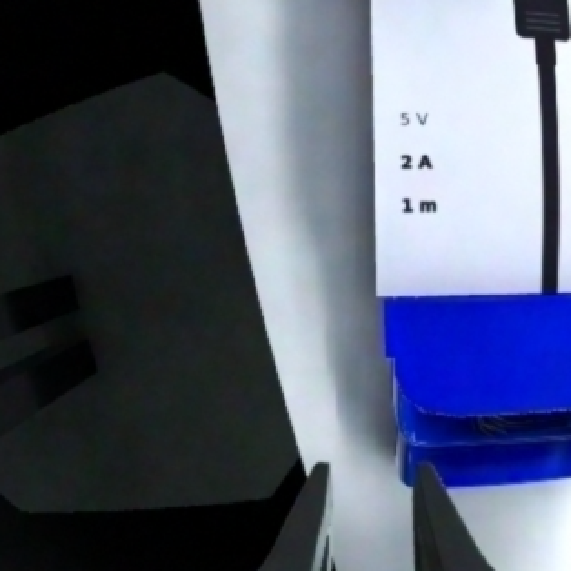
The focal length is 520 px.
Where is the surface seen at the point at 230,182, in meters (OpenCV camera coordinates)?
(-0.071, -0.128, 0.638)

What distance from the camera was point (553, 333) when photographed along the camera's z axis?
0.328ft

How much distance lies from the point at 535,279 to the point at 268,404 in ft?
1.954

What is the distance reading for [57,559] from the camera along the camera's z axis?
112.1 cm

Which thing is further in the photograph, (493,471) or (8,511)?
(8,511)

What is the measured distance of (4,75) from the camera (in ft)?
3.063

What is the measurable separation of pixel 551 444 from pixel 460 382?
0.053 metres

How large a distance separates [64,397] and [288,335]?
2.292 feet

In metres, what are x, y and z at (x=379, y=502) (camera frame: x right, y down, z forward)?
(0.028, 0.068, 0.149)

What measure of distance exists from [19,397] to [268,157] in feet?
1.730

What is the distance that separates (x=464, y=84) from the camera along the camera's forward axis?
10.5 cm

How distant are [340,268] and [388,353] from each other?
0.041m

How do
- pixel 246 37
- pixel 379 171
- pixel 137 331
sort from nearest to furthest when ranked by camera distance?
1. pixel 379 171
2. pixel 246 37
3. pixel 137 331

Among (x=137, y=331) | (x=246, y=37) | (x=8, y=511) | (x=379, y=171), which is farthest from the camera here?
(x=8, y=511)

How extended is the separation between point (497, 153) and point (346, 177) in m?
0.042

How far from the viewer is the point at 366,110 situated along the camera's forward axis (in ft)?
0.430

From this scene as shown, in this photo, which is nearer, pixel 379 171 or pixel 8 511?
pixel 379 171

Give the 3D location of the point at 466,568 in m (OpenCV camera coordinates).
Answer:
(0.027, 0.045, 0.070)

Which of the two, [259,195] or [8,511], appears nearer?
[259,195]

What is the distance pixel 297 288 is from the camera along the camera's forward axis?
0.466 ft

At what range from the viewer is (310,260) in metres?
0.140

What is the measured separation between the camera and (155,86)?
24.95 inches

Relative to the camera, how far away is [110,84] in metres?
0.898
